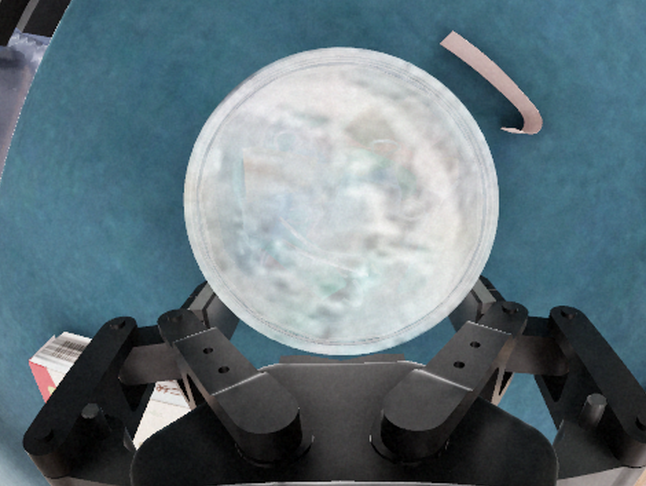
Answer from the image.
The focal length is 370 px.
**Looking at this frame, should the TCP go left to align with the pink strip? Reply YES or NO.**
NO

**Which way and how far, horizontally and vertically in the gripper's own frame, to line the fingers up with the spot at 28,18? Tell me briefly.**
It's 20.1 cm to the left and 15.3 cm up.

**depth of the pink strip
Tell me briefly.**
The pink strip sits about 15.1 cm away.

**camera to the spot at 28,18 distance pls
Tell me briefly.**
Approximately 14.6 cm.

